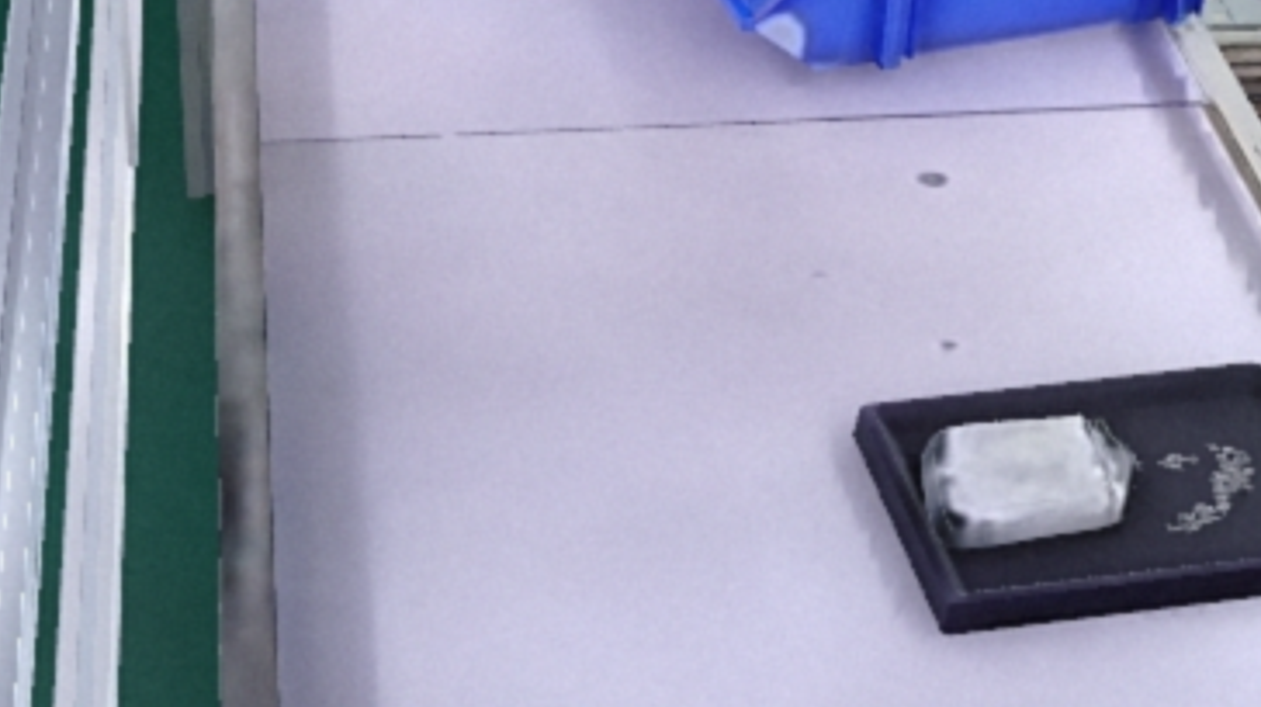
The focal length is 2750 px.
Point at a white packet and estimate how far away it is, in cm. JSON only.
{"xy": [1020, 483], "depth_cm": 141.2}
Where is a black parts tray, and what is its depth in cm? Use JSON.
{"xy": [1144, 566], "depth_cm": 138.8}
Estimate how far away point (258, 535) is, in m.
1.379
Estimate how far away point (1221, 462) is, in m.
1.460
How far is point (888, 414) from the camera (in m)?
1.463
